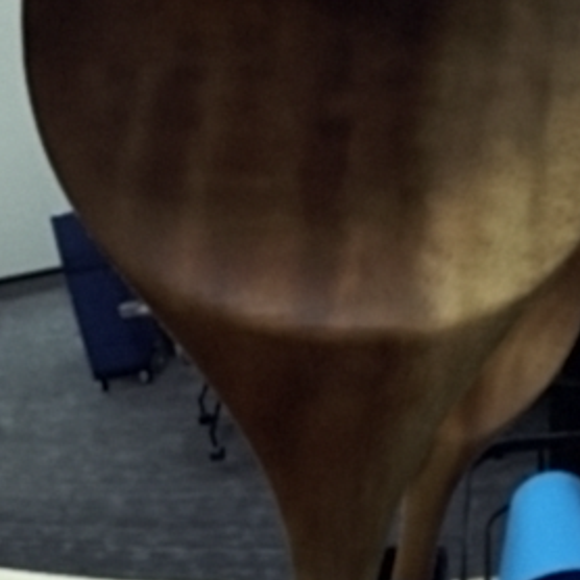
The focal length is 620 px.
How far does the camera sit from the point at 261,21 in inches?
2.66

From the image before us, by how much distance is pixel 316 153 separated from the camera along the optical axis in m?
0.070

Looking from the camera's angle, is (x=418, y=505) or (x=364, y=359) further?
(x=418, y=505)

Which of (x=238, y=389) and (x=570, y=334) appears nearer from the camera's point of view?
(x=238, y=389)

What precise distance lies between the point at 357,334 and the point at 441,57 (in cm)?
3.4

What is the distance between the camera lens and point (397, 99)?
69 mm

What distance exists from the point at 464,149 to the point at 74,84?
0.045 m

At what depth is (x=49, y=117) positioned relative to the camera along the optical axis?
0.063 metres

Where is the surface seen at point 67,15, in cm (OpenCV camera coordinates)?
(-2.5, -3.1, 6.1)

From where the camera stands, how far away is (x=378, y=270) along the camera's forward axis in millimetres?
68

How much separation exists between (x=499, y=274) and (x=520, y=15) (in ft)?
0.100

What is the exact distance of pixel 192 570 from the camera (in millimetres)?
1675

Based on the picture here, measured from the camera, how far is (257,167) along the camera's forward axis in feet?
0.228

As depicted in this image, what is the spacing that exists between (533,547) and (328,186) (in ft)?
0.831

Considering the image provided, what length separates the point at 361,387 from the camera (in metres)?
0.066

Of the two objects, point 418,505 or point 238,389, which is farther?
point 418,505

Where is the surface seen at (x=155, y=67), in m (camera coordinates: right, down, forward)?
(-0.015, -0.025, 0.067)
